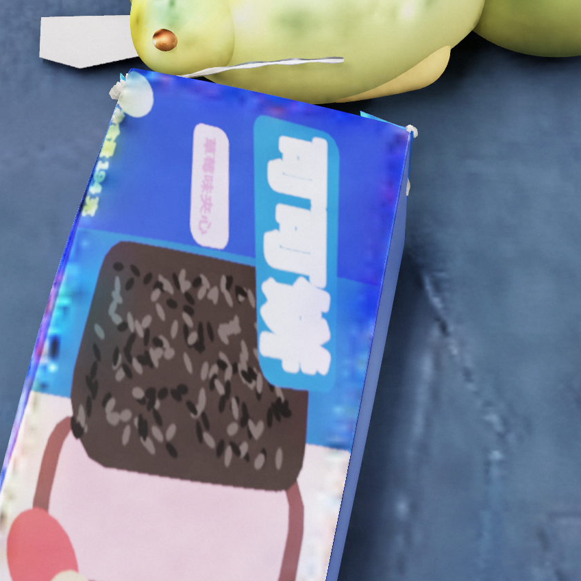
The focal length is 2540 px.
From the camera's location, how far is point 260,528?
70.0cm

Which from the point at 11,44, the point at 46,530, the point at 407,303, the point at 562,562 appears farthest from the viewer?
the point at 11,44

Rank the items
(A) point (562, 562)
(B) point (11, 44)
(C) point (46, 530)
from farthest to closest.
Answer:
(B) point (11, 44)
(A) point (562, 562)
(C) point (46, 530)

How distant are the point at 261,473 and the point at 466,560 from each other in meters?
0.082

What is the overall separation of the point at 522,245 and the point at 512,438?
72 mm

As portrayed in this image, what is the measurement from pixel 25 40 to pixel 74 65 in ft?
0.076

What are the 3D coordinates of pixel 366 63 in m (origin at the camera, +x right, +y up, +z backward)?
(0.024, 0.071, -0.794)

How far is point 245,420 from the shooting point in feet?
2.356

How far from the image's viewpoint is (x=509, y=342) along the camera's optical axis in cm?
79.8

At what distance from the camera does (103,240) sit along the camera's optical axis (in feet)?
2.454

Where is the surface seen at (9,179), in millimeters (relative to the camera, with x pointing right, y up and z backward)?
(-92, 36, -830)

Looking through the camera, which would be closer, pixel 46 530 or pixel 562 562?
pixel 46 530

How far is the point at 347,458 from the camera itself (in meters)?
0.712

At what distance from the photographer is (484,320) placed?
802 millimetres

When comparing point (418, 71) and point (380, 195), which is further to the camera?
point (418, 71)

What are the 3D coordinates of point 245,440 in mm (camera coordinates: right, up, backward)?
(-13, -42, -715)

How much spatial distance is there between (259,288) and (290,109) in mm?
66

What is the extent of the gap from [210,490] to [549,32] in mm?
208

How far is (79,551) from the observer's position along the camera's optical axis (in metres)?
0.696

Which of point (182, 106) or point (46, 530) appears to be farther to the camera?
point (182, 106)

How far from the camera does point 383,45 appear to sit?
79.1 cm

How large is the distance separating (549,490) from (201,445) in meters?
0.118

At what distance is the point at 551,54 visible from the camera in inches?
32.89
